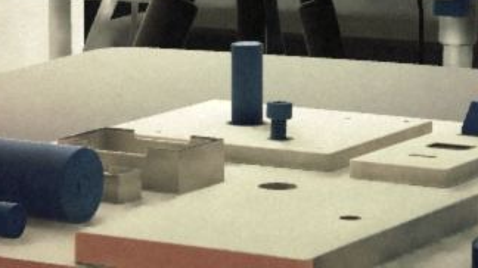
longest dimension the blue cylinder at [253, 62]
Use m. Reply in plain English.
The maximum extent of the blue cylinder at [253, 62] is roughly 0.04 m.

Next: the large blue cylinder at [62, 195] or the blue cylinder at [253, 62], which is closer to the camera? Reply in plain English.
In the depth comparison of the large blue cylinder at [62, 195] and the blue cylinder at [253, 62], the closer one is the large blue cylinder.

